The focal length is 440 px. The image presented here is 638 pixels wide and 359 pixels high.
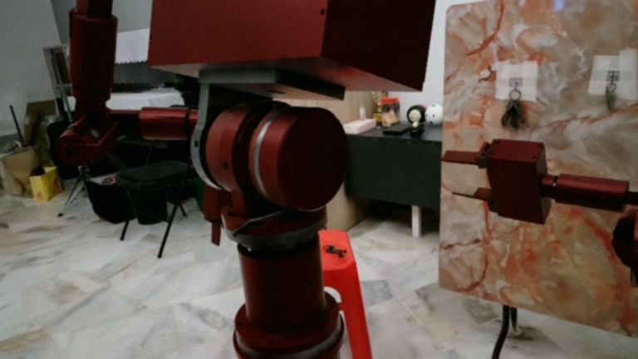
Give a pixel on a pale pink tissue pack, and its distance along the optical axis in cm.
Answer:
(350,128), 234.3 cm

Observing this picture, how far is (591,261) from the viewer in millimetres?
1181

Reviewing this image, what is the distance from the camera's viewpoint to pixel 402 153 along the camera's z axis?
217.6 centimetres

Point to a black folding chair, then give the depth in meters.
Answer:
(159, 179), 2.371 meters

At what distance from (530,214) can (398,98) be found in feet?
5.835

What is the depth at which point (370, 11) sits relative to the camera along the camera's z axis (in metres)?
0.373

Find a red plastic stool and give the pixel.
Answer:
(332,270)

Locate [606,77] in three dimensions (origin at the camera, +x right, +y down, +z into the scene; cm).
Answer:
(71.1, -25.2, 107.5)

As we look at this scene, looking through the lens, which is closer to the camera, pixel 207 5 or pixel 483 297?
pixel 207 5

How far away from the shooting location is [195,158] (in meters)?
0.506

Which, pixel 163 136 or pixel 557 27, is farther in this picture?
pixel 557 27

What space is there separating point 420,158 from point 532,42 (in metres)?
1.005

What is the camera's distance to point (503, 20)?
118.4 cm

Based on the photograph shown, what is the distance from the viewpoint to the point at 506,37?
118.8 centimetres

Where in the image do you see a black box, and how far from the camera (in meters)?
(398, 130), 2.225 meters

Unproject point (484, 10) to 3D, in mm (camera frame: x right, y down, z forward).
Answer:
(459, -468, 1205)

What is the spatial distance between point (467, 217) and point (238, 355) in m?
1.006

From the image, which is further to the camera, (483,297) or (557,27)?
(483,297)

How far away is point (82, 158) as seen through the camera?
0.797 metres

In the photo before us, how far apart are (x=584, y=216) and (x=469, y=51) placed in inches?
21.71

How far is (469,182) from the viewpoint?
133.1 cm
